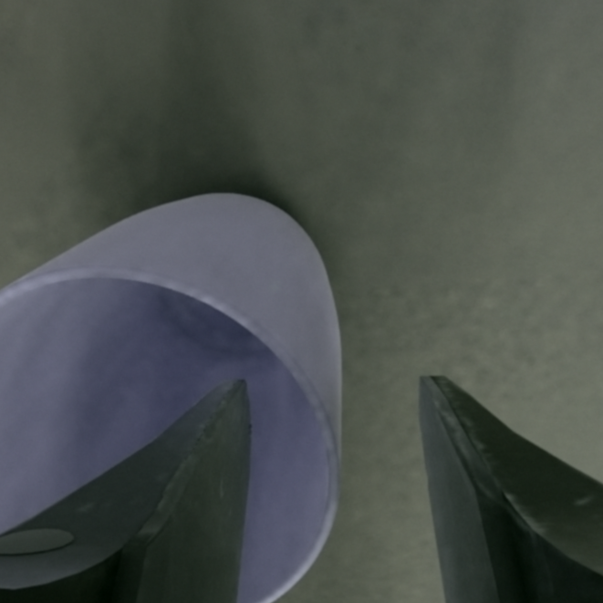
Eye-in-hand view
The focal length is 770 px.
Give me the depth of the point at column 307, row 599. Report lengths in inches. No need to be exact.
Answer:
11 in.
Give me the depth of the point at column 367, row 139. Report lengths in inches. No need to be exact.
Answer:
9 in.
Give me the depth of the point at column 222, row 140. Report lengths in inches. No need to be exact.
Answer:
9 in.
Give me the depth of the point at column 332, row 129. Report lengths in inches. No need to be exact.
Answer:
9 in.
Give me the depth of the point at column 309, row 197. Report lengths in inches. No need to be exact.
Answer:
9 in.
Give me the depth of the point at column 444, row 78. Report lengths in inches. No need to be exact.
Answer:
8 in.
